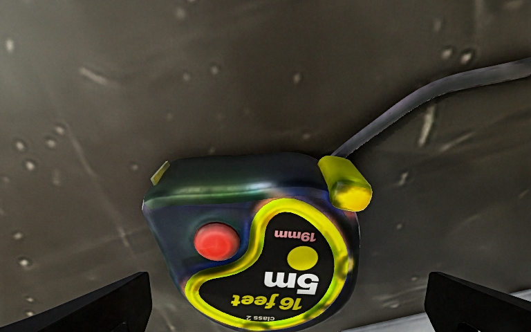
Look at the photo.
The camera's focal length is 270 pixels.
Relative to my fingers, point column 257, row 317 is on my left.
